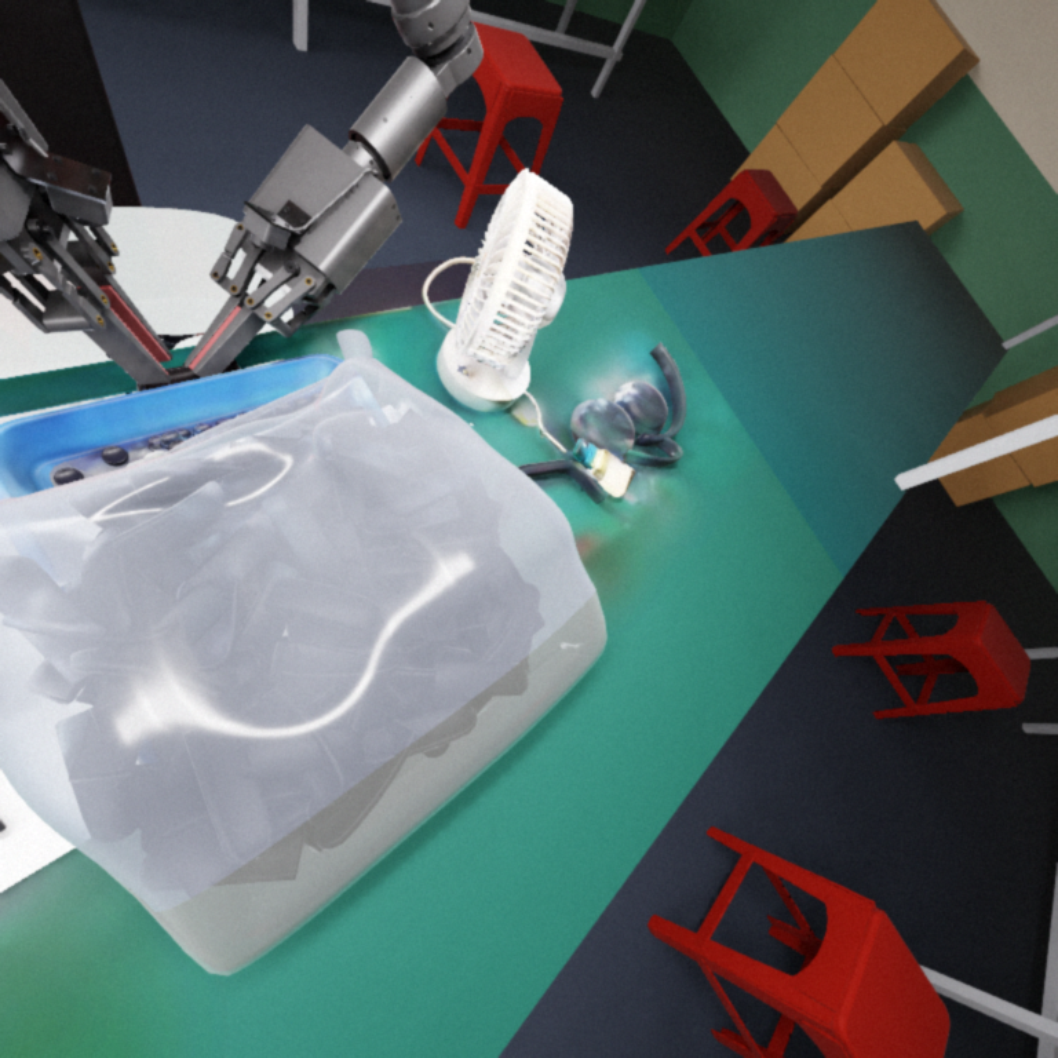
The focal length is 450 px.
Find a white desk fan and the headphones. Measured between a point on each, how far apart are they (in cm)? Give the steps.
White desk fan: pixel (470, 347), depth ~ 42.5 cm
Headphones: pixel (598, 424), depth ~ 59.2 cm
Gap across the image ~ 15.2 cm
Depth gap = 59.2 - 42.5 = 16.7 cm
Distance = sqrt(gap across the image**2 + depth gap**2) = sqrt(15.2**2 + 16.7**2) = 22.6 cm
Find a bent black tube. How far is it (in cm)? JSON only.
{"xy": [575, 471], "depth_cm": 56.6}
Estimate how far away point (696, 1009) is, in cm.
114.8
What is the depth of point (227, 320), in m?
0.394
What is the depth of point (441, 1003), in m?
0.347
